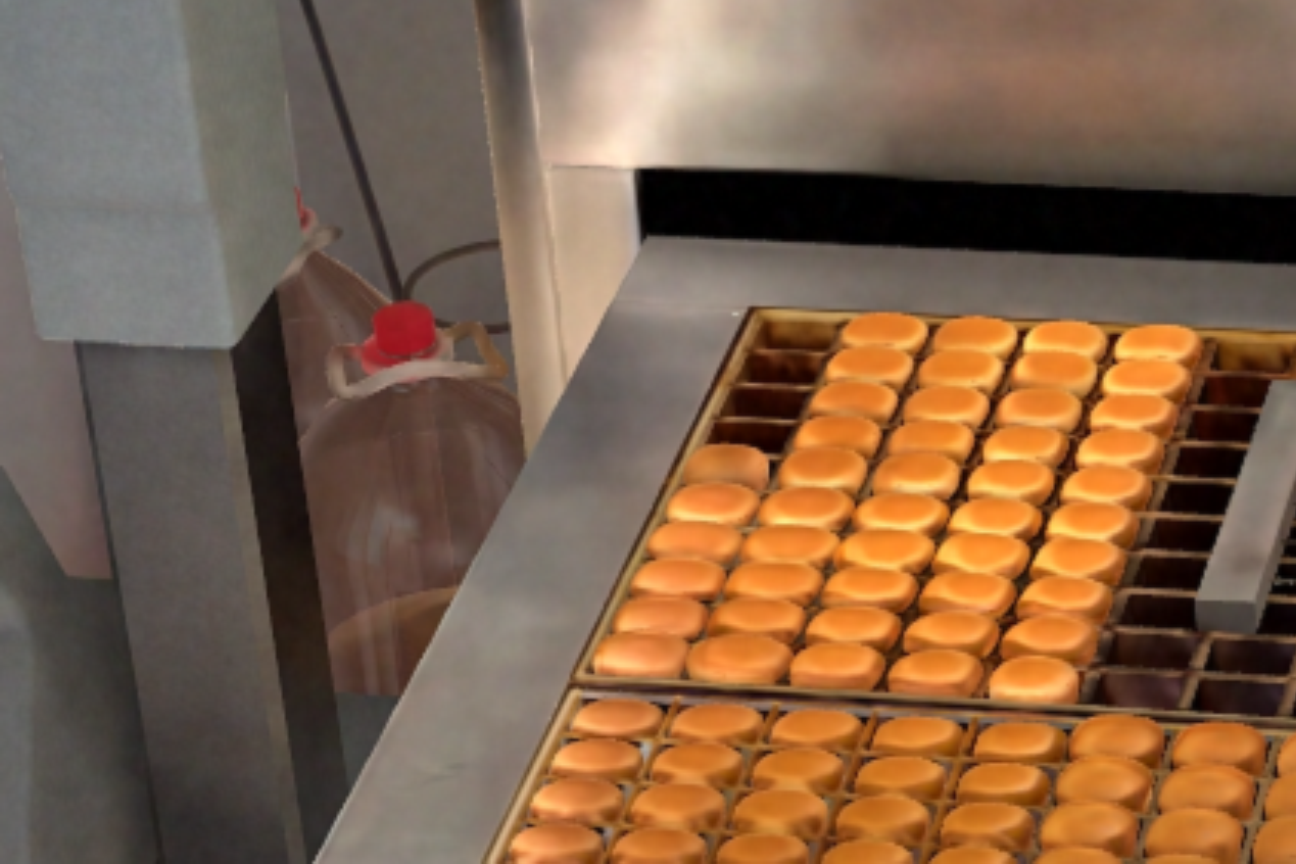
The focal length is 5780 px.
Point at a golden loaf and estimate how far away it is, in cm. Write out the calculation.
Pixel: (1024, 482)
Endpoints: (968, 482), (1053, 482)
Span in the image = 1053 - 968 = 85 px
True span ≈ 5.8 cm
Distance = focal length * true span / span in the image = 5780 * 5.8 / 85 = 394.4 cm
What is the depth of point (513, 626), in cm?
382.8
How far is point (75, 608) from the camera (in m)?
4.489
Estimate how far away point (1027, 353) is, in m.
4.092
